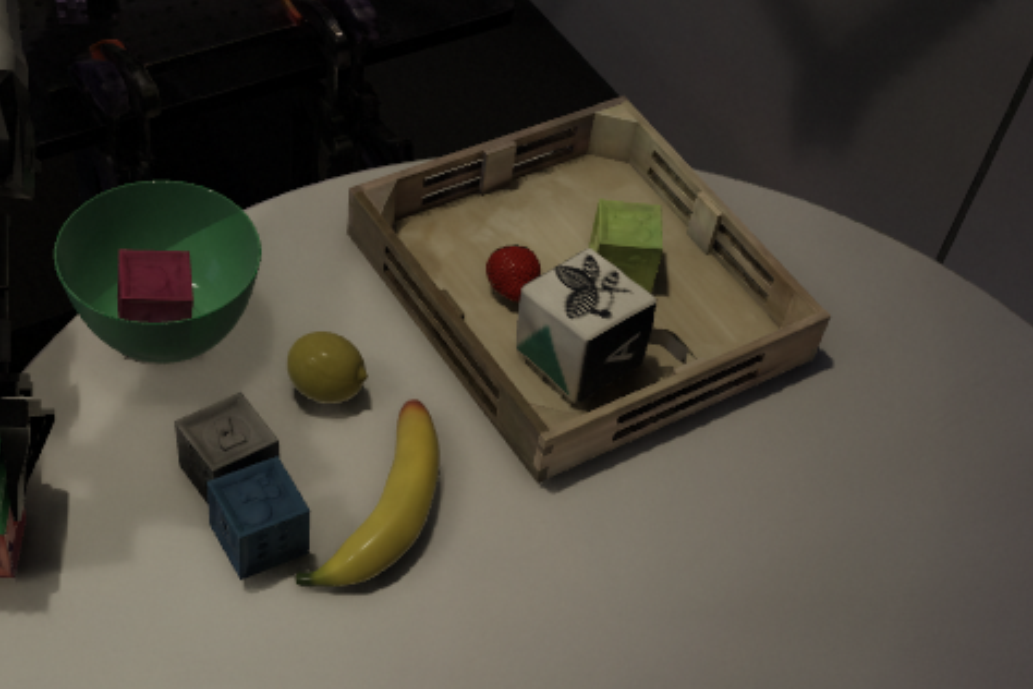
Prompt: Edge to edge, how wide is the lemon @ <317, 371> (centimetres)? Round it.
Response: 6 centimeters

Prompt: what is distance of the toy banana @ <402, 528> to the camera
[centimetres] Round it.
Response: 109 centimeters

